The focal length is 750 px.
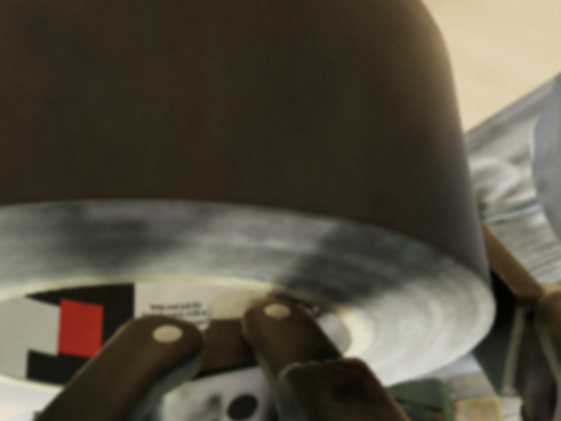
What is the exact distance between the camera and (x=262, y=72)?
0.101 m

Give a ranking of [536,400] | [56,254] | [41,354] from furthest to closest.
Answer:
[41,354], [536,400], [56,254]

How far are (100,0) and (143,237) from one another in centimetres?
3.3

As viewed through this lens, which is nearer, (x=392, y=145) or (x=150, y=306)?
(x=392, y=145)

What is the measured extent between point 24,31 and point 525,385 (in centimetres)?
10.2

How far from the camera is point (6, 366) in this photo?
159 mm

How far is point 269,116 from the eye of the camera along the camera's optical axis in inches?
3.87

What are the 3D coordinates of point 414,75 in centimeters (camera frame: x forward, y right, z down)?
(12.0, 2.1, -2.1)

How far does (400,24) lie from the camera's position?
4.85 inches

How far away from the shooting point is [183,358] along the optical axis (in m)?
0.112

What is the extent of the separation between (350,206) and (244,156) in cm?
1.5

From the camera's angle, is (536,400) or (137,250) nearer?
(137,250)

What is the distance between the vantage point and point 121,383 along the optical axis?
0.104 metres

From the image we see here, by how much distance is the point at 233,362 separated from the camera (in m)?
0.120

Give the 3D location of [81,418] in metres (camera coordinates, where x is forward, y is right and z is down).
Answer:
(0.097, -0.026, 0.027)

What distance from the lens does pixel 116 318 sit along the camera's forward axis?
0.185m

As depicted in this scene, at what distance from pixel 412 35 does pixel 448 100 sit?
0.014 meters

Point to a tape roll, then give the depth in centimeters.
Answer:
(195,152), 9.3 centimeters
